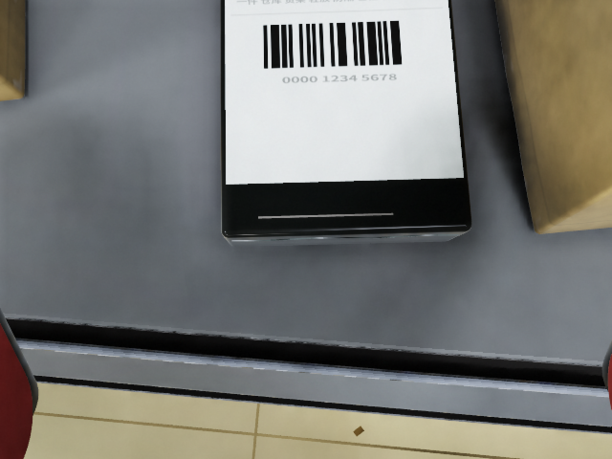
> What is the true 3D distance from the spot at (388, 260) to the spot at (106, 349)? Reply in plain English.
Straight-line distance, the spot at (388, 260) to the spot at (106, 349): 103 mm.
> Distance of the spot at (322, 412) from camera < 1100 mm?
Yes
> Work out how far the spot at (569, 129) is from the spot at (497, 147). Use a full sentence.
As the crow flies, the spot at (569, 129) to the spot at (497, 147) is 42 mm.
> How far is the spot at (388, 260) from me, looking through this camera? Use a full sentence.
The spot at (388, 260) lies at roughly 193 mm from the camera.
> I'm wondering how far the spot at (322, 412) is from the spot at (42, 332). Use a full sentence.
The vector from the spot at (42, 332) to the spot at (322, 412) has a length of 637 mm.
